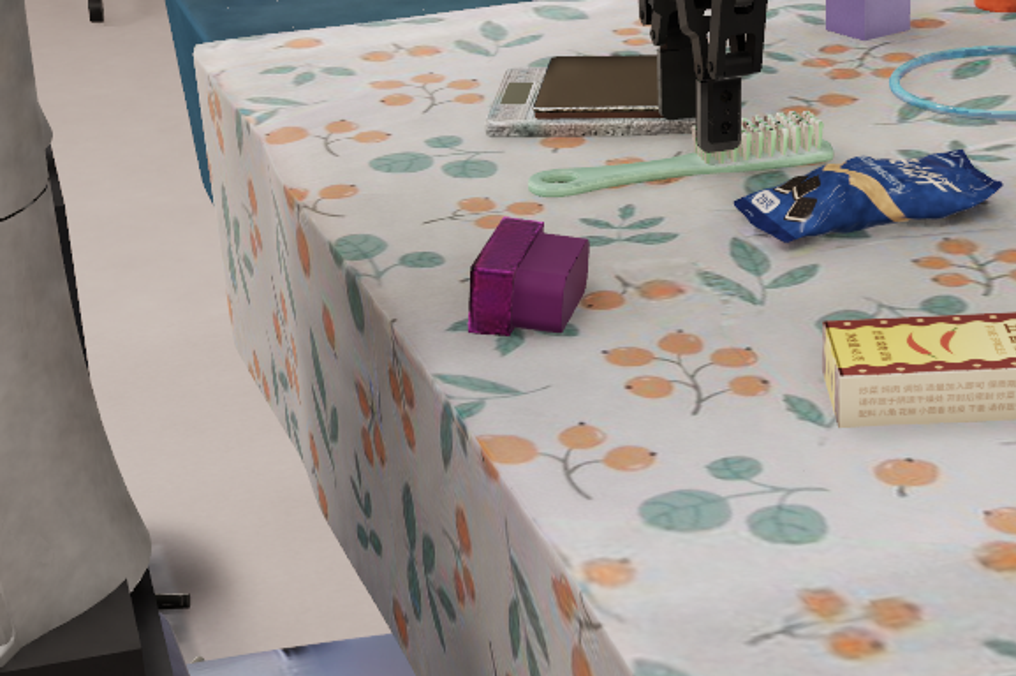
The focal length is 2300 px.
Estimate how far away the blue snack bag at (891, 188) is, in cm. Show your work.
Real span ≈ 12.0 cm
Opposite edges: (741, 211), (985, 174)
Span in pixels = sqrt((985 - 741)^2 + (211 - 174)^2) = 247 px
Distance from the camera = focal length * real span / span in pixels = 2300 * 12.0 / 247 = 111.7 cm
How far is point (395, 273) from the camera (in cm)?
108.2
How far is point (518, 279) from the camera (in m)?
1.002
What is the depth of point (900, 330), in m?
0.943
